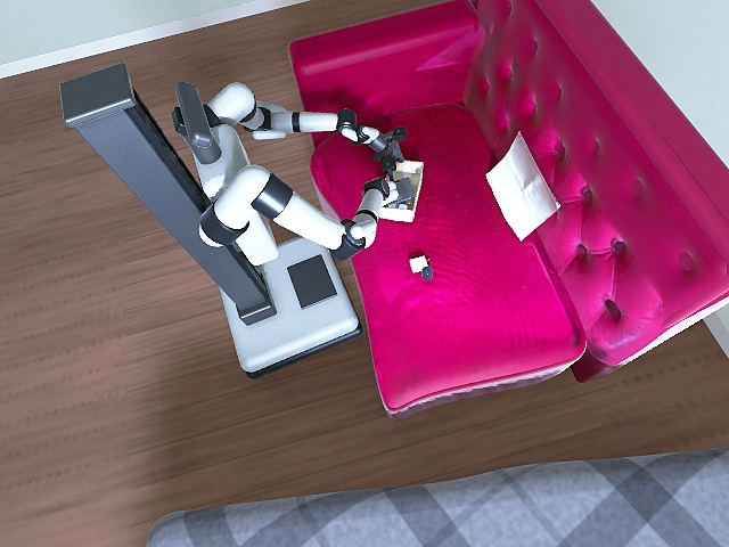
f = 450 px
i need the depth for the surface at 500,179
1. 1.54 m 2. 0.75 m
1
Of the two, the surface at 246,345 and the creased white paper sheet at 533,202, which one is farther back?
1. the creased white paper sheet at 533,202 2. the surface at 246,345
2
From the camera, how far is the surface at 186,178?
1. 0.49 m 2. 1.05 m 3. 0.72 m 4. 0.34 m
2
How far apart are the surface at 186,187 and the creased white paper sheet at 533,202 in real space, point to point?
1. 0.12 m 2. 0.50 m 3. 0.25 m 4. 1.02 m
4
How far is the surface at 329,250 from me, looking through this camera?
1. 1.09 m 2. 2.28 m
1
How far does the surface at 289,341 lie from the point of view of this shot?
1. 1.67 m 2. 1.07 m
1
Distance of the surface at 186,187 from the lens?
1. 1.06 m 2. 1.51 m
1
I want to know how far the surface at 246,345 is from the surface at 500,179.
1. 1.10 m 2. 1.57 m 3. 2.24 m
1
